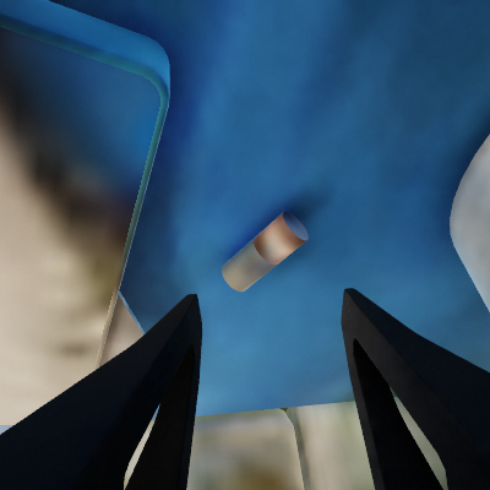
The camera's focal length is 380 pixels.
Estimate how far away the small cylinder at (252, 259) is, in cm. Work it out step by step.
True size ≈ 3.8 cm
Endpoints: (226, 281), (300, 221)
Apparent size = √((300 - 226)² + (281 - 221)²) = 95 px
Depth = focal length × true size / apparent size = 380 × 3.8 / 95 = 15.2 cm
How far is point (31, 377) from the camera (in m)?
0.154
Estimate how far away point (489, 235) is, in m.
0.131
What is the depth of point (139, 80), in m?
0.081
